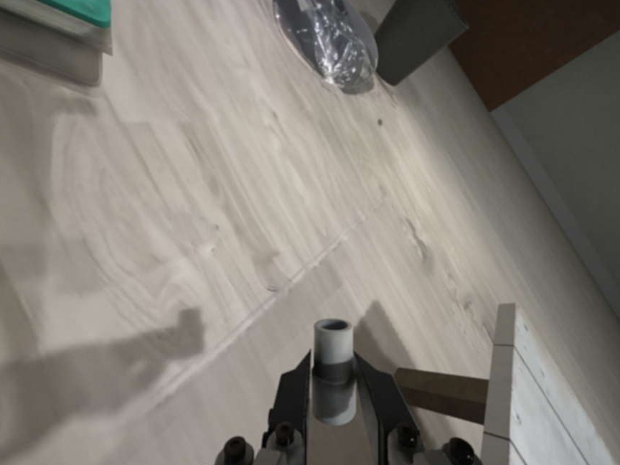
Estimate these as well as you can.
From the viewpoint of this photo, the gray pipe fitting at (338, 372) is eleven centimetres away.
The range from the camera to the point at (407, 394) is thirty-eight centimetres.
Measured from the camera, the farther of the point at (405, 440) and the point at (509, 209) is the point at (509, 209).
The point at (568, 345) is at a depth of ninety-six centimetres.
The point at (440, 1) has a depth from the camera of sixty-one centimetres.
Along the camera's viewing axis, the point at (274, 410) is eight centimetres out.
